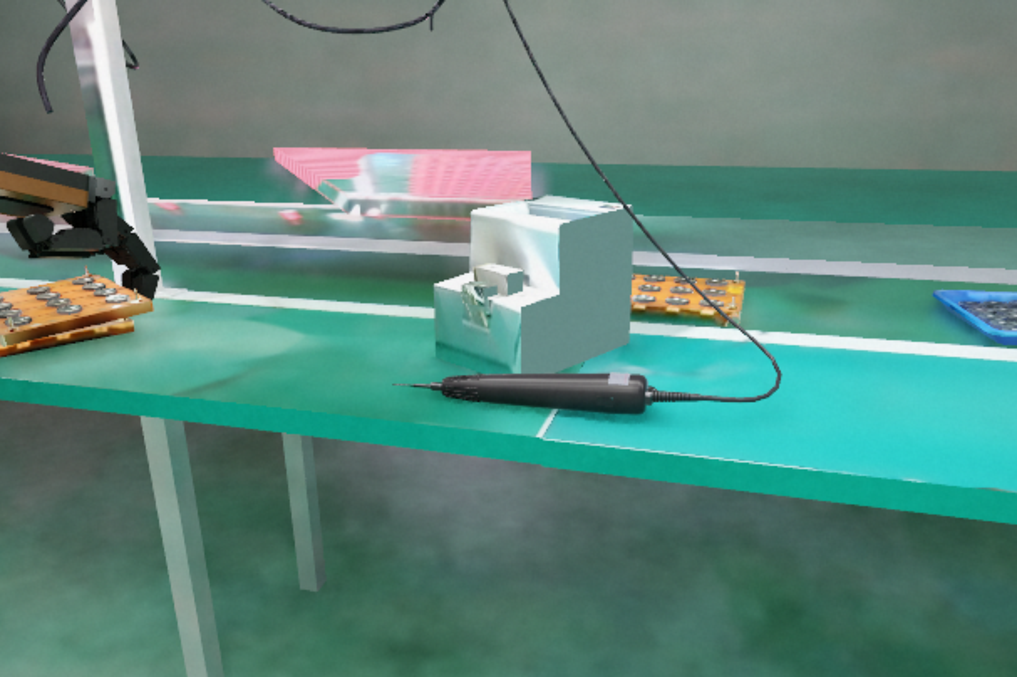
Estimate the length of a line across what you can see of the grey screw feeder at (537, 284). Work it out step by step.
Actual size ≈ 21.1 cm
Opposite edges: (433, 284), (631, 284)
Size in the image = 631 − 433 = 198 px
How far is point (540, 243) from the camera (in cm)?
79.3
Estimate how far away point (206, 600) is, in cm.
131.6
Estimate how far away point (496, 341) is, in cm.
79.2
